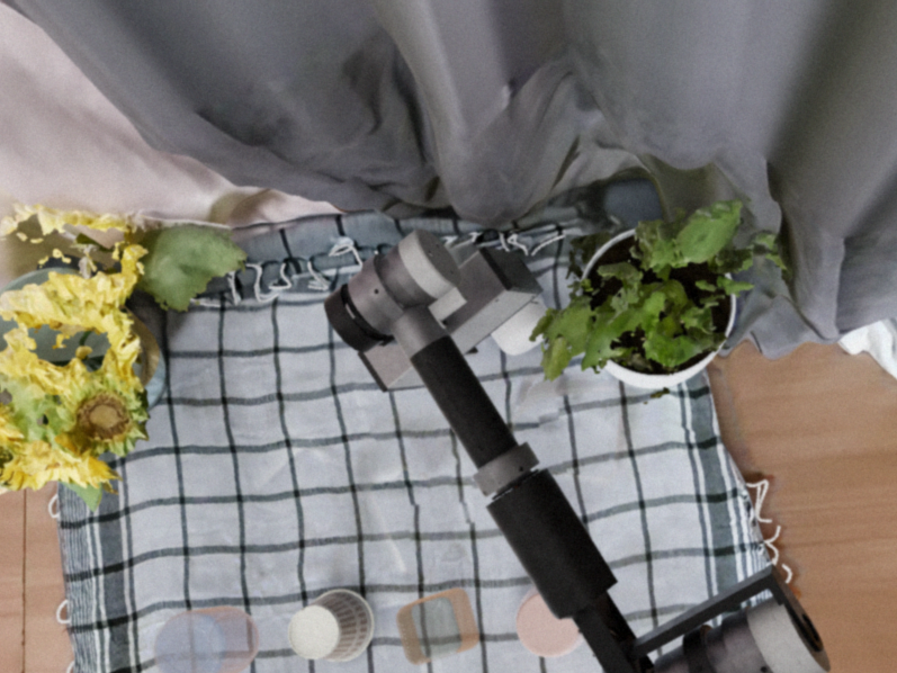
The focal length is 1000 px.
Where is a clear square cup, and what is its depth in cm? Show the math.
Position in the image: (438, 626)
Edge pixels: (427, 596), (446, 657)
Apparent span = sqrt((446 - 427)**2 + (657 - 596)**2) = 64 px
Physical span ~ 5.9 cm
Distance = focal length * physical span / apparent span = 1000 * 5.9 / 64 = 92.2 cm
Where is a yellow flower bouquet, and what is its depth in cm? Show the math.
Position in the image: (106, 420)
Edge pixels: (75, 492), (128, 214)
Apparent span = sqrt((128 - 75)**2 + (492 - 214)**2) = 283 px
Physical span ~ 26.8 cm
Distance = focal length * physical span / apparent span = 1000 * 26.8 / 283 = 94.7 cm
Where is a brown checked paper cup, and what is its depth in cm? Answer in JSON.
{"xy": [337, 630], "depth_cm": 95.9}
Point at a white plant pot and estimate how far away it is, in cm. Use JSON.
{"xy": [622, 302], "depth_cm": 86.7}
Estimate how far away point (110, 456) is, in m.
1.102
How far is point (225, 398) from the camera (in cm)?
110.5
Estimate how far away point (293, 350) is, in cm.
111.2
